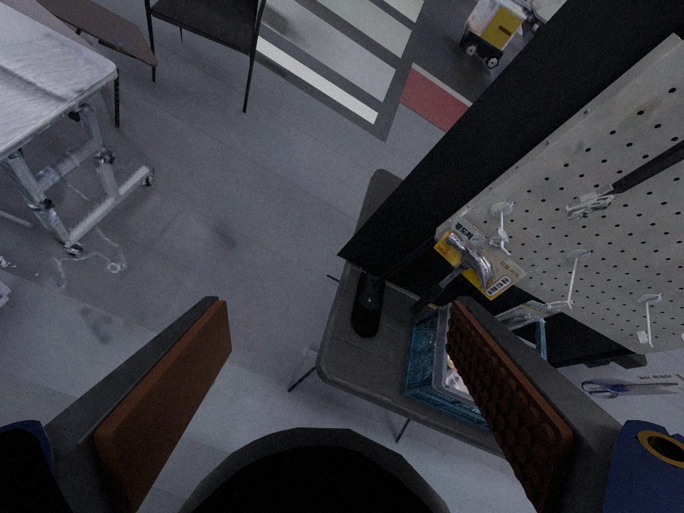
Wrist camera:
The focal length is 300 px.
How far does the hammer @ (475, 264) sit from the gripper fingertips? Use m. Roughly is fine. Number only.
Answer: 0.45
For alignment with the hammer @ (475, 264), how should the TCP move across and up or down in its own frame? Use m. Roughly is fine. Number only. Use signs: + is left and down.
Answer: -0.23, 0.10
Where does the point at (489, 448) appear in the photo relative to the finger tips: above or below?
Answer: below
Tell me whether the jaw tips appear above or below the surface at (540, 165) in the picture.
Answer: below
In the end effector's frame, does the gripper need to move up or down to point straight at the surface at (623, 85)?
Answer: up
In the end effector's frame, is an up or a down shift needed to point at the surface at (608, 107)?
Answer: up
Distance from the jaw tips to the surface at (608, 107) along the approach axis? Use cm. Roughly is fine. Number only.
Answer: 28
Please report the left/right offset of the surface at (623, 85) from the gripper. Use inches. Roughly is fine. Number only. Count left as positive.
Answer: -13
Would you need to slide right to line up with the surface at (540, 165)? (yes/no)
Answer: yes
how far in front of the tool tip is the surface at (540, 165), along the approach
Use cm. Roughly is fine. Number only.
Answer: 34
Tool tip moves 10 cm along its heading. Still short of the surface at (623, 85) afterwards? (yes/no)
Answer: yes
